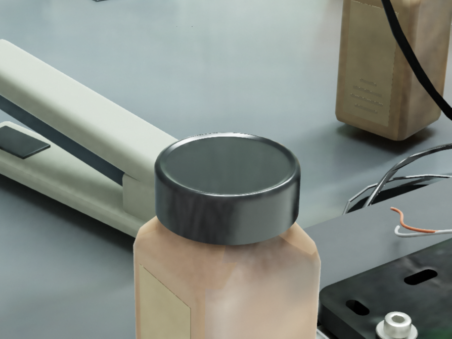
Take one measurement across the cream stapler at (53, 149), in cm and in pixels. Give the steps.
Physical size ≈ 5.5 cm
Opposite edges: (35, 189), (84, 85)
Size in pixels = √((84 - 35)² + (189 - 85)²) = 115 px
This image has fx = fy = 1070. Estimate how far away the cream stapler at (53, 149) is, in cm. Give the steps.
Distance = focal length · physical size / size in pixels = 1070 · 5.5 / 115 = 51.2 cm
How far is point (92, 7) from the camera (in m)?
0.764
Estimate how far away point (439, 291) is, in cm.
41.8
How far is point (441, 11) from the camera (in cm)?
54.3
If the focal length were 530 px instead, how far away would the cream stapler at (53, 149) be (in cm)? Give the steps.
Distance = focal length · physical size / size in pixels = 530 · 5.5 / 115 = 25.3 cm
